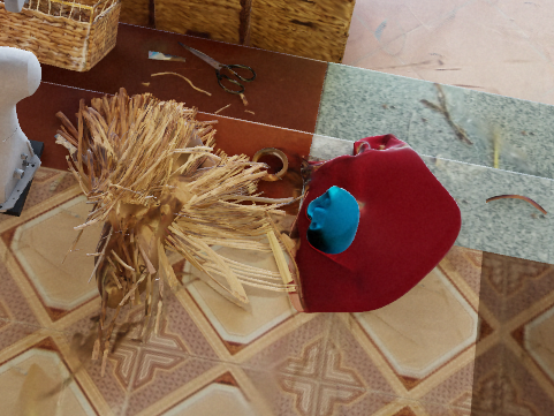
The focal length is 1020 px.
the scissors at pixel column 199, row 54–the spot at column 329, row 182 distance - 0.64 metres
greater camera distance (the red cloth at pixel column 419, row 236, the scissors at pixel column 199, row 54) - the scissors
Euclidean distance the red cloth at pixel column 419, row 236 to the spot at column 103, row 169 - 0.76 metres
